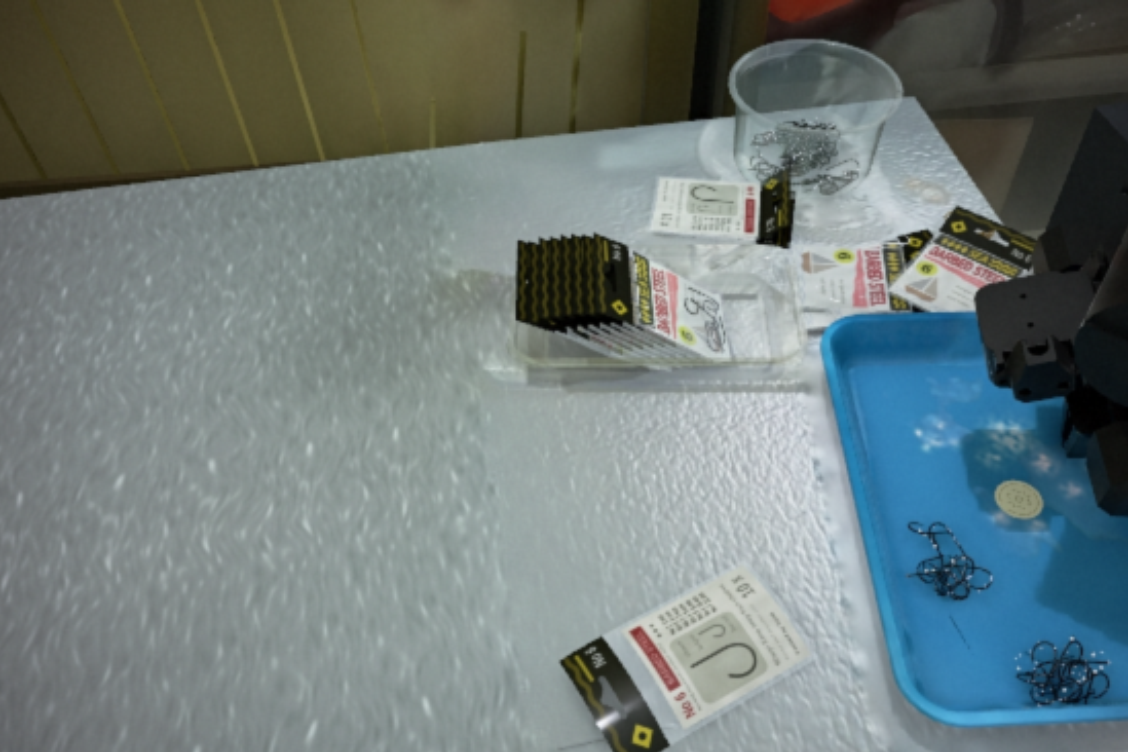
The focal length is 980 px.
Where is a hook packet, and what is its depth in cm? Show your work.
Location: (668, 210)
Edges: (651, 205), (790, 210)
Apparent span = sqrt((790 - 651)^2 + (210 - 205)^2) = 139 px
Real span: about 10.5 cm
Distance = focal length * real span / apparent span = 980 * 10.5 / 139 = 74.0 cm
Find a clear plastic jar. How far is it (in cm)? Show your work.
Location: (872, 95)
Edges: (735, 119), (887, 119)
Apparent span = 887 - 735 = 152 px
Real span: about 11.3 cm
Distance = focal length * real span / apparent span = 980 * 11.3 / 152 = 72.9 cm
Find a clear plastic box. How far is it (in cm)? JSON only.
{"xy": [779, 309], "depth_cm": 65.8}
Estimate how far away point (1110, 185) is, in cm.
84.5
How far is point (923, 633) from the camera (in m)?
0.514
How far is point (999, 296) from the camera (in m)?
0.513
